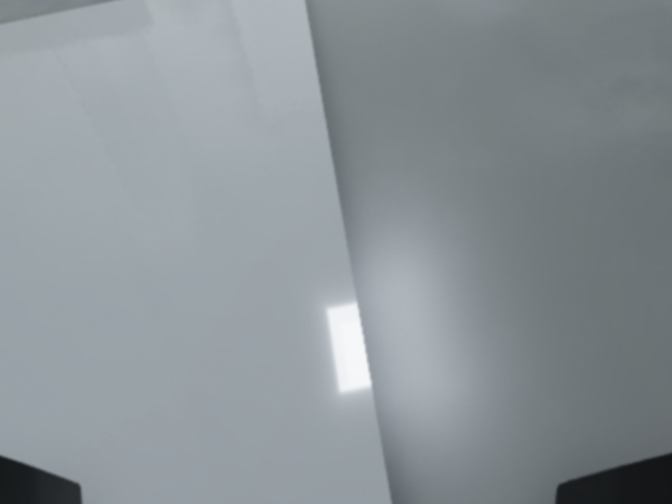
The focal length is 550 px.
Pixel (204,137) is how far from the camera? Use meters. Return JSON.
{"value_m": 0.210}
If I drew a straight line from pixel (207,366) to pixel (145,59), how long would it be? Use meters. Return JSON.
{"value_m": 0.185}
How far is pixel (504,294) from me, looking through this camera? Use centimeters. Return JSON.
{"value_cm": 15.4}
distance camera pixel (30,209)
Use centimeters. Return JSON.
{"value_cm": 19.4}
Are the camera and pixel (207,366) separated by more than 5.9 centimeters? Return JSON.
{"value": true}
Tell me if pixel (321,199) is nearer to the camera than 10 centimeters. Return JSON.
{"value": false}
